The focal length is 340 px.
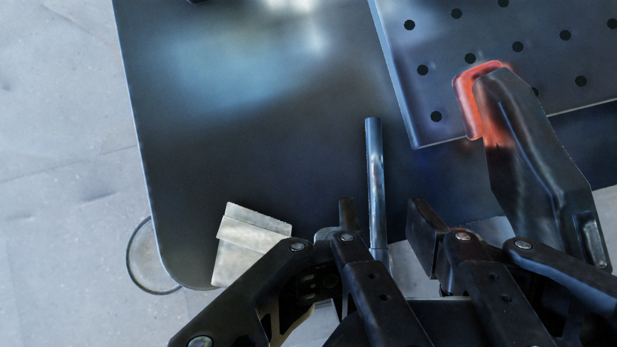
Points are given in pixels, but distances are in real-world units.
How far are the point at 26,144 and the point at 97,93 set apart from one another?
0.838 feet

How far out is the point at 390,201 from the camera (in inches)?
7.24

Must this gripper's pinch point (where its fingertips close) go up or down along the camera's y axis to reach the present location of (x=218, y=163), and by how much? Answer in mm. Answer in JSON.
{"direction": "up", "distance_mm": 26}

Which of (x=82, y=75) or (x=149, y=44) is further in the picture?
(x=82, y=75)

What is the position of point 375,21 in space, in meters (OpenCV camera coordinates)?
(0.037, -0.084, 0.190)

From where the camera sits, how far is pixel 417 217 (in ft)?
0.498

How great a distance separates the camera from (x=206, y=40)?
7.68 inches

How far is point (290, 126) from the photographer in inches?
7.44

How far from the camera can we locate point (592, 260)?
0.128m

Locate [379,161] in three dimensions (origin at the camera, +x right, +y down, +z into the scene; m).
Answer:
(0.037, -0.006, 0.177)

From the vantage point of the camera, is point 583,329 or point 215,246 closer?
point 583,329

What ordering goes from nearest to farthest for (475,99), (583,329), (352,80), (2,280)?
(583,329), (475,99), (352,80), (2,280)

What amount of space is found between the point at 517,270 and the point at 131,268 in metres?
1.044

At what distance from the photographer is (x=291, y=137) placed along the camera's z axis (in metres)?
0.188

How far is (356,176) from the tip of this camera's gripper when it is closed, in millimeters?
27

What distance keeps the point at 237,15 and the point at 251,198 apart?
10.5 centimetres

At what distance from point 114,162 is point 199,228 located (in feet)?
3.167

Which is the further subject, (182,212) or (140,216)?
(140,216)

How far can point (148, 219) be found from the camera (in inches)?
37.93

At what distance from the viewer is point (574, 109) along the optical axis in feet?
0.602

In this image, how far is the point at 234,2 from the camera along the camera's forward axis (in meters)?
0.197

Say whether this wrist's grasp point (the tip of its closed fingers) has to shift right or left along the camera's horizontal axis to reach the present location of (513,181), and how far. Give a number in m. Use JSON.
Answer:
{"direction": "right", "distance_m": 0.055}

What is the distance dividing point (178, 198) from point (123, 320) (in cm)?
97.3

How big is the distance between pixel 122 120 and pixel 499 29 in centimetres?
106.1

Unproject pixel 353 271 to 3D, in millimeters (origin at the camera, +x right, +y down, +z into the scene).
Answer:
(13, 28, 97)

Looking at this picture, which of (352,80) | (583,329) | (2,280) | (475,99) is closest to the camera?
(583,329)

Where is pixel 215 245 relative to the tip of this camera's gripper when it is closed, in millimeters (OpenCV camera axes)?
(-85, 18, 14)
